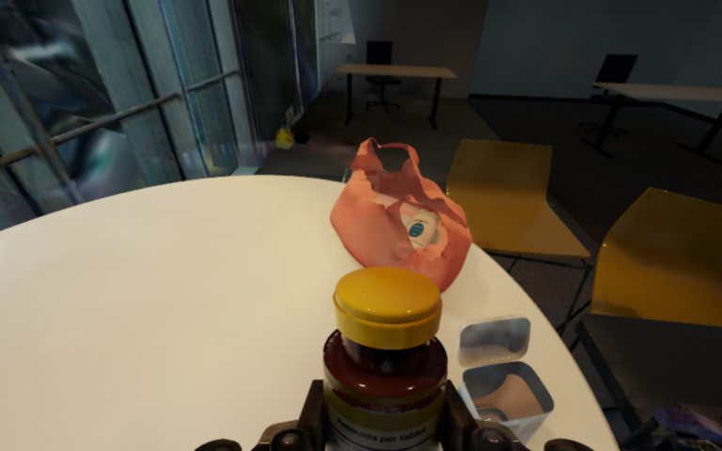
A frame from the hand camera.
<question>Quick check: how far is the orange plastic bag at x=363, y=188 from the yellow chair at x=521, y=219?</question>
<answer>Approximately 990 mm.</answer>
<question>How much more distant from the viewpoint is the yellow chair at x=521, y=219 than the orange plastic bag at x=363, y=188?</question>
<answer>Approximately 767 mm.</answer>
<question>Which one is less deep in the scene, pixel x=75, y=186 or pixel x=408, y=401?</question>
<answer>Pixel x=408, y=401.</answer>
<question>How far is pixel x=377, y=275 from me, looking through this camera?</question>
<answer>Approximately 121 mm.</answer>
